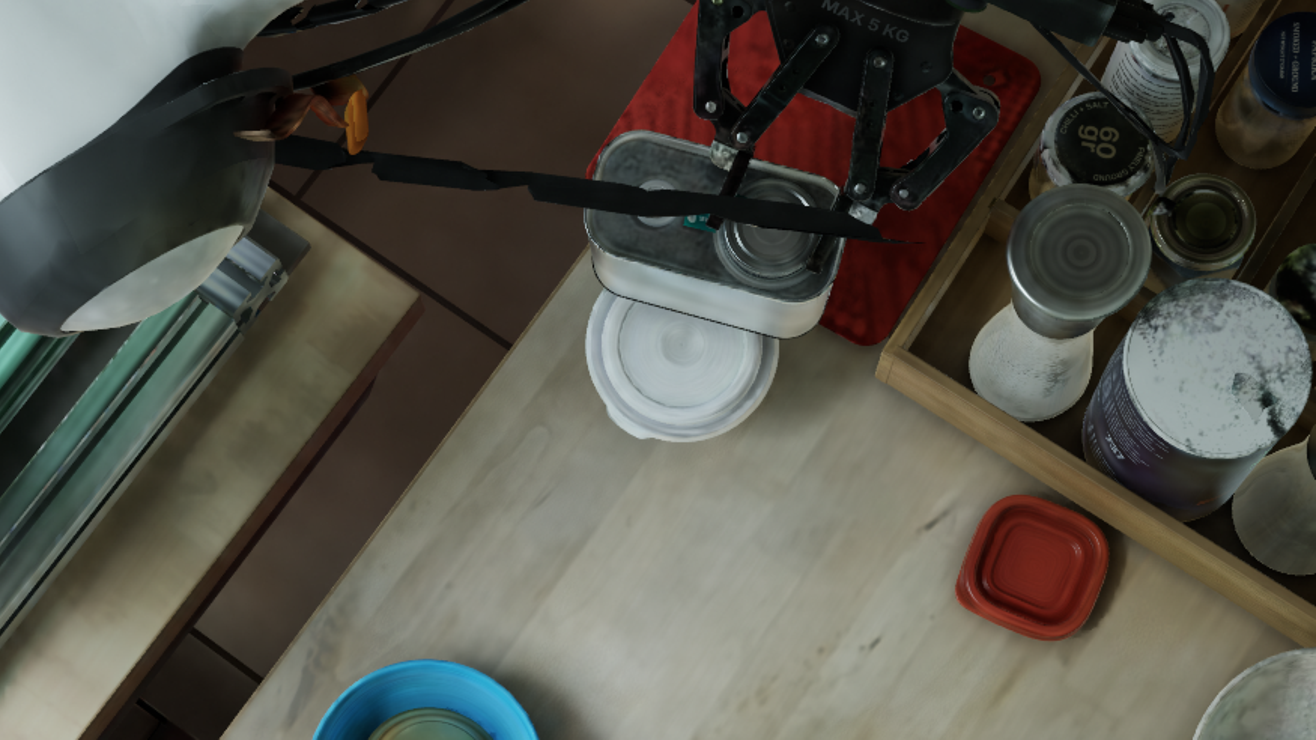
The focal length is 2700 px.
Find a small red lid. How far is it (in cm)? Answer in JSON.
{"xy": [1009, 581], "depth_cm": 135.7}
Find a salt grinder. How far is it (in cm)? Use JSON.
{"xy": [1014, 360], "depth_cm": 131.8}
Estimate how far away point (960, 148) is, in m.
1.152
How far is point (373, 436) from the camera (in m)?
2.331
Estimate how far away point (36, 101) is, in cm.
82.6
